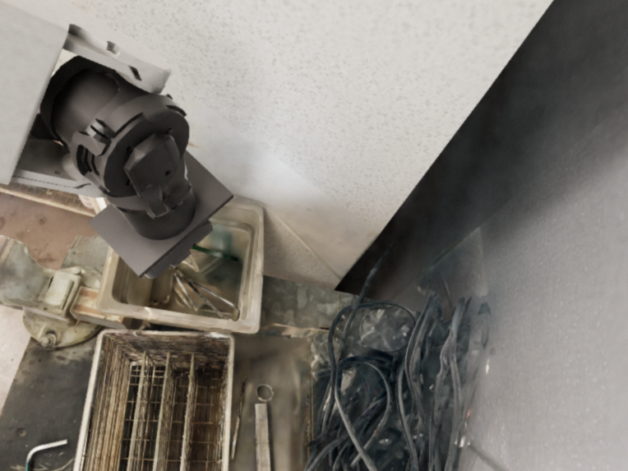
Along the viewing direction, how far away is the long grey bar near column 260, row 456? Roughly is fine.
Around 25 inches.
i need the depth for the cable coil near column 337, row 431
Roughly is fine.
Around 26 inches.
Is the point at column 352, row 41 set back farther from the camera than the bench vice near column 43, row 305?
No.
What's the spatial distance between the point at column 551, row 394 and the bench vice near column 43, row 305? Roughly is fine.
Around 25 inches.
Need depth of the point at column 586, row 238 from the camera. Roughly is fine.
Around 22 inches.
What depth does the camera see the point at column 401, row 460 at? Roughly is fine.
Around 27 inches.
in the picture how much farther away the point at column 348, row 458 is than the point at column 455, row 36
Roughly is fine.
Around 13 inches.
